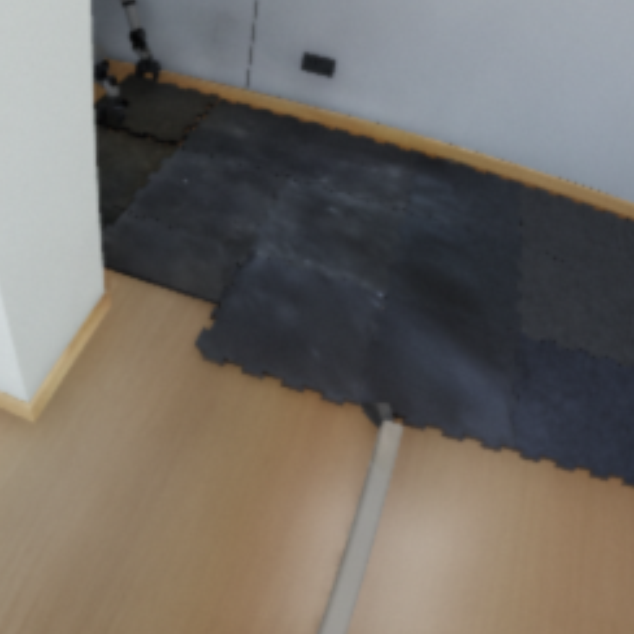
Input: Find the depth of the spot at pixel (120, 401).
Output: 1.66 m
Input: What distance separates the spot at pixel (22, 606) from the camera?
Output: 1.23 m
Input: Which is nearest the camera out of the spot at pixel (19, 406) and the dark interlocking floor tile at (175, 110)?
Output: the spot at pixel (19, 406)
